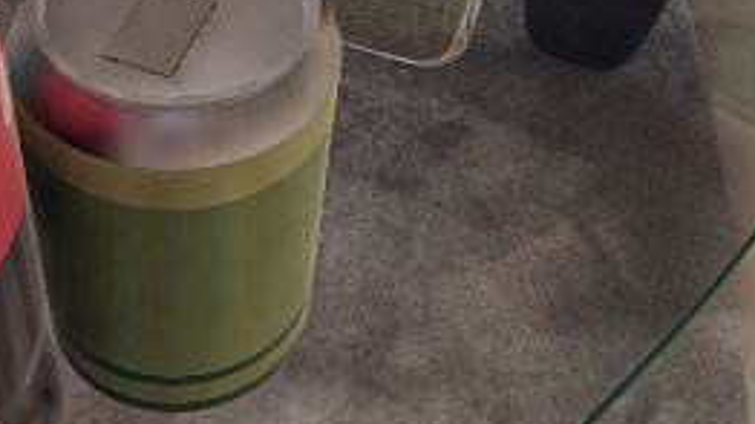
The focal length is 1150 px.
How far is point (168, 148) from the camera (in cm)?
20.9
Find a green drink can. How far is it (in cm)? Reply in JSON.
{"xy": [171, 151], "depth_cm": 20.9}
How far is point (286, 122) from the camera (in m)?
0.218
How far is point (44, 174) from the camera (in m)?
0.225
